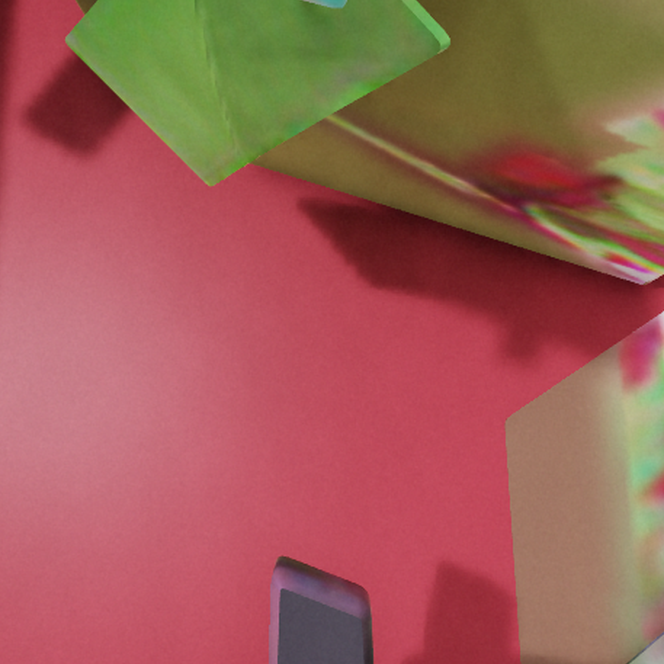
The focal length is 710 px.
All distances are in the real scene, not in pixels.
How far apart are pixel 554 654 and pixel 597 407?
3.05 inches

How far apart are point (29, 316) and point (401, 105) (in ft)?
0.49

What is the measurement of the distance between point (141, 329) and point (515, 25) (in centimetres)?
16.1

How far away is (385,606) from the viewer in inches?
8.83

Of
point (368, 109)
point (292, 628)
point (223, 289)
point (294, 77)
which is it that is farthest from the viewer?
point (223, 289)

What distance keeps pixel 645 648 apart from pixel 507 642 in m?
0.04

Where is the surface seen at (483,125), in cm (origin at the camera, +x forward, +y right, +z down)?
(16.9, 3.7, -5.1)

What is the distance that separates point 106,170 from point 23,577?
137mm

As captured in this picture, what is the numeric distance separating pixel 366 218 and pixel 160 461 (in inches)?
4.21

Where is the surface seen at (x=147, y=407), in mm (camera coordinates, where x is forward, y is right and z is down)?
(238, -61, 25)

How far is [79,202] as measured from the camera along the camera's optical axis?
251mm

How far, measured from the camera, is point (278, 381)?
23.8cm

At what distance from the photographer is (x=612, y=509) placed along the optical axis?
8.90 inches

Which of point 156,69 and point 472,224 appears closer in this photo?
point 156,69

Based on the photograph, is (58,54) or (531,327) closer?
(531,327)

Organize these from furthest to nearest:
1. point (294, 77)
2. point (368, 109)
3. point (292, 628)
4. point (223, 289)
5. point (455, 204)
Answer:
1. point (223, 289)
2. point (455, 204)
3. point (368, 109)
4. point (292, 628)
5. point (294, 77)

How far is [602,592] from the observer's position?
0.728 feet

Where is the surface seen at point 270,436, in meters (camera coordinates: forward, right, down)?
(0.235, -0.020, 0.034)

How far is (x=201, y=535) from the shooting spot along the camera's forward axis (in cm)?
23.0

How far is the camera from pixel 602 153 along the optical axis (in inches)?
6.42

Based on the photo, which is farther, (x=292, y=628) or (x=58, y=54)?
(x=58, y=54)

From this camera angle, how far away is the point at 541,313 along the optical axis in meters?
0.24

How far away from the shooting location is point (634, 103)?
0.14 metres
